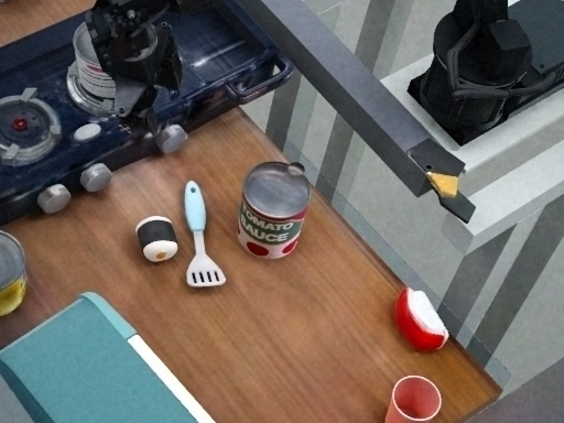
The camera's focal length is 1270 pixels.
**Question:** Not the pixel distance, the real one: how far is the tomato sauce can @ [275, 226] from the pink plastic cup @ [413, 401] in inches?
**Answer:** Approximately 7.8 in.

**Question:** What's the distance to the pink plastic cup @ [413, 401] from the camera position in inches?
**Answer:** About 44.2 in.

**Question:** Say the depth of the sushi @ [160, 234]. (Unit: inches)
**Answer:** Maybe 45.8 in.

**Question:** Which object, the point at [555, 148] or the tomato sauce can @ [275, 226], has more distance to the camera?
**Answer:** The point at [555, 148], by depth.

**Question:** How much more distant from the viewpoint is the point at [321, 89] than the point at [141, 119] in inches?
**Answer:** By about 10.6 in.

**Question:** Find the real distance, not the image one, between the sushi @ [160, 234] and the point at [336, 418]. (Unit: inches)
**Answer:** approx 9.1 in

